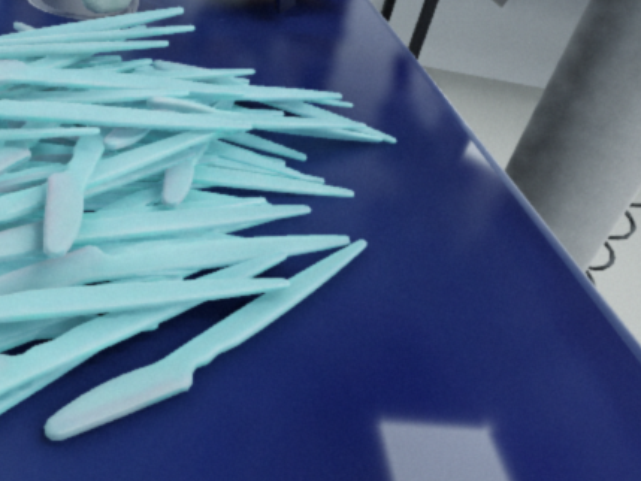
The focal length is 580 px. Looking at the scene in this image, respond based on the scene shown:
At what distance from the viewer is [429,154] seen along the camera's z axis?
0.357 m

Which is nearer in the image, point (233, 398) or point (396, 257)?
point (233, 398)

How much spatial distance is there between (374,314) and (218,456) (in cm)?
8.7

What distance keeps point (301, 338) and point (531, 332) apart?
0.098m

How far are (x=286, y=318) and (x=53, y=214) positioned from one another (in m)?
0.088

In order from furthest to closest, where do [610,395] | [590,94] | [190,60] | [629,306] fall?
[629,306] → [590,94] → [190,60] → [610,395]

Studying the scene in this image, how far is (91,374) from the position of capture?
0.171 m

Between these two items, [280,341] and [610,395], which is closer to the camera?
[280,341]

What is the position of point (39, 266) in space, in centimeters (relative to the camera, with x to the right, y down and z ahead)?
(-9.1, 0.8, 18.1)

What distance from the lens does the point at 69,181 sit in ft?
0.652

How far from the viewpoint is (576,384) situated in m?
0.225

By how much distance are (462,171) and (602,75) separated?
42.5 cm

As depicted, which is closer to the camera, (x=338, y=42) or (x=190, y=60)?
(x=190, y=60)

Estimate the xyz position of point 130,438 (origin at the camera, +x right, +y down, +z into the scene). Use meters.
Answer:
(-0.052, 0.054, 0.159)

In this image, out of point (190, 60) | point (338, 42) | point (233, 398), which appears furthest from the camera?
point (338, 42)

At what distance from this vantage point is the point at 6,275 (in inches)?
6.91

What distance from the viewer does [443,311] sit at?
9.42 inches

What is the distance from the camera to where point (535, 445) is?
0.646 ft

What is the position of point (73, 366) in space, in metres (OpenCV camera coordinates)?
(-0.074, 0.038, 0.170)

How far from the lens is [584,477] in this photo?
0.192 metres

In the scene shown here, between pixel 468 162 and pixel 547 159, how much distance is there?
17.01 inches

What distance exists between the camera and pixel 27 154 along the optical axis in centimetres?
21.0

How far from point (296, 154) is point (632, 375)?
179 mm
